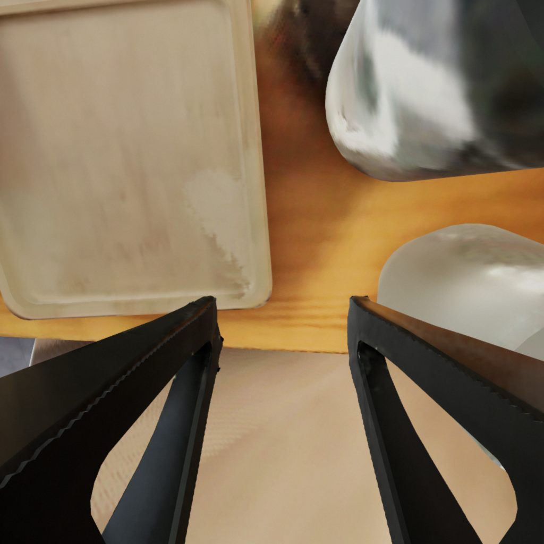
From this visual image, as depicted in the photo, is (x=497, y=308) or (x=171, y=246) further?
(x=171, y=246)

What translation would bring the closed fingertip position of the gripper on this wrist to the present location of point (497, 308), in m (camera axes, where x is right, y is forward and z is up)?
(0.075, 0.014, 0.000)

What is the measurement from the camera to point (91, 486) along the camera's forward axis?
3.0 centimetres

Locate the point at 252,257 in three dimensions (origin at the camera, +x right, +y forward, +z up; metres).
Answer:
(-0.013, 0.205, 0.010)

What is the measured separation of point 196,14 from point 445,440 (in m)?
0.337

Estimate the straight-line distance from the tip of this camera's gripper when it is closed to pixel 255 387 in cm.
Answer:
20.9

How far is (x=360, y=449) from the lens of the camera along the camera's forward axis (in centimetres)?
23.7

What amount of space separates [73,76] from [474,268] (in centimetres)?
24.2

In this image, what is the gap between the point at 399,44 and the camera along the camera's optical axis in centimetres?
7.8

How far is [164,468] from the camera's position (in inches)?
2.40

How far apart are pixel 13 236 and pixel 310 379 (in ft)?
0.879

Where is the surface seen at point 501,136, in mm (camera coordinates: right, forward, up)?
(54, 70, 32)

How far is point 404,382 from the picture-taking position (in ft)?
0.930

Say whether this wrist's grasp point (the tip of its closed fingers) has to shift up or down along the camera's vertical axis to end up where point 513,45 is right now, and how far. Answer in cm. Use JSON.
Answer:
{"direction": "up", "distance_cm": 5.1}

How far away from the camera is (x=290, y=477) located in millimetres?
220

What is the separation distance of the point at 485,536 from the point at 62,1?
1.307 ft

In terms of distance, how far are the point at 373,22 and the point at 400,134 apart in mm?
34

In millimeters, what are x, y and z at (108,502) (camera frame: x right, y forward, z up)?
(-100, 182, -141)

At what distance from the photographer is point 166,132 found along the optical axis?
187 millimetres

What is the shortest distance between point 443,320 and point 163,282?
6.93 inches

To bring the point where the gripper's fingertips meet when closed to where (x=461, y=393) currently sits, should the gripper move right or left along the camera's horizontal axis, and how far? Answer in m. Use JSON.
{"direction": "right", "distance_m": 0.021}

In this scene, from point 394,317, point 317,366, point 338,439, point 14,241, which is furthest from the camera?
point 317,366

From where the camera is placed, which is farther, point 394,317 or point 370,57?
point 370,57

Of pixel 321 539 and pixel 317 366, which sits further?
pixel 317 366

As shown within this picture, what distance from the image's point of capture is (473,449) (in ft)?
0.732

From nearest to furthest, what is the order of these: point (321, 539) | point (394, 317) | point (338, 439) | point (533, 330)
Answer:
point (394, 317), point (533, 330), point (321, 539), point (338, 439)

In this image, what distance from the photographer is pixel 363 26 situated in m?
0.101
